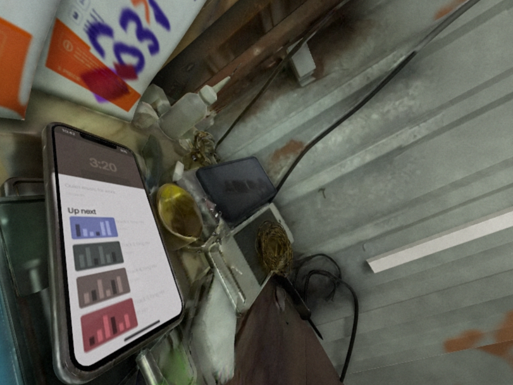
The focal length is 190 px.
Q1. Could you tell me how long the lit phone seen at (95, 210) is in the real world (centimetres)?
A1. About 13.7 centimetres.

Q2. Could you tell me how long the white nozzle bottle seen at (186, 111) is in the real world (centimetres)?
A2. About 6.8 centimetres.

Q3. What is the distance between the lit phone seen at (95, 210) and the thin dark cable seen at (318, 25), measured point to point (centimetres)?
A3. About 32.7 centimetres.

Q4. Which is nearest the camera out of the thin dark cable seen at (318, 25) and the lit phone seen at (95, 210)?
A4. The lit phone.

